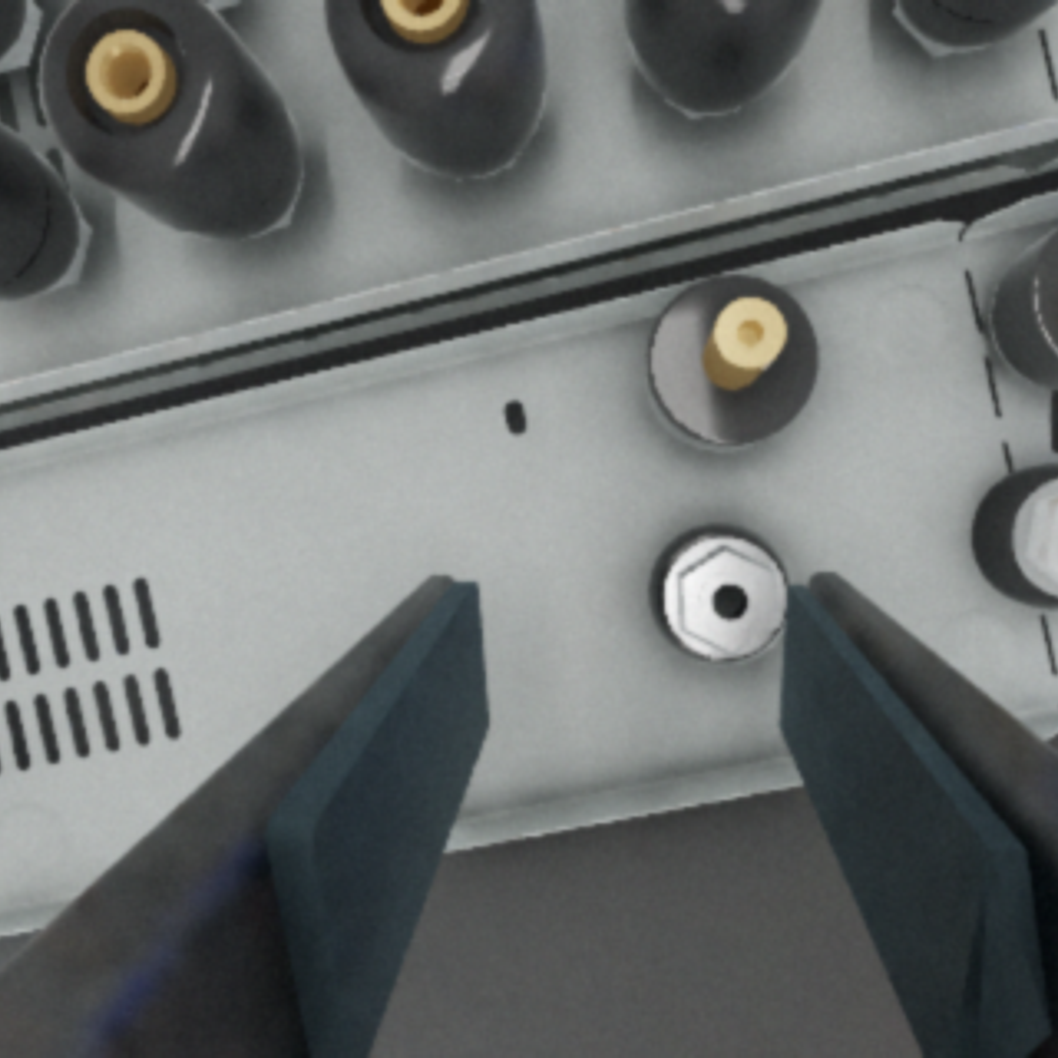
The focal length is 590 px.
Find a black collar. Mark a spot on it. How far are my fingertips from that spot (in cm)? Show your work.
Where the fingertips would meet: at (630, 656), depth ≈ 7.8 cm
Black collar: at (709, 636), depth ≈ 11.3 cm
Ahead = object depth − fingertip depth = 11.3 − 7.8 = 3.5 cm
Right of the fingertips ≈ 1.8 cm
Down from the fingertips ≈ 0.4 cm
Total distance = √(ahead² + right² + down²) = √(3.5² + 1.8² + 0.4²) = 4.0 cm
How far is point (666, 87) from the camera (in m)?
0.099
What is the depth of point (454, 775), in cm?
6.4
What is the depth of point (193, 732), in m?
0.135
